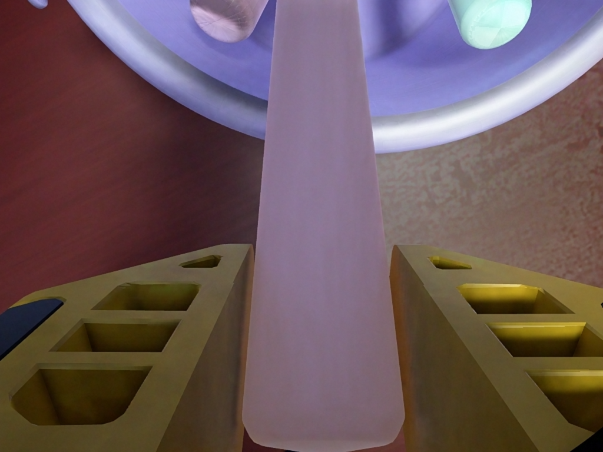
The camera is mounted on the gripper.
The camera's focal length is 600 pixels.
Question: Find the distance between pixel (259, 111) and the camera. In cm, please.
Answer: 19.4

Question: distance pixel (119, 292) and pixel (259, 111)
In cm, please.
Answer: 12.5

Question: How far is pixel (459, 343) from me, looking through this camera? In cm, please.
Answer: 6.4

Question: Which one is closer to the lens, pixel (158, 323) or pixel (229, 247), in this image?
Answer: pixel (158, 323)

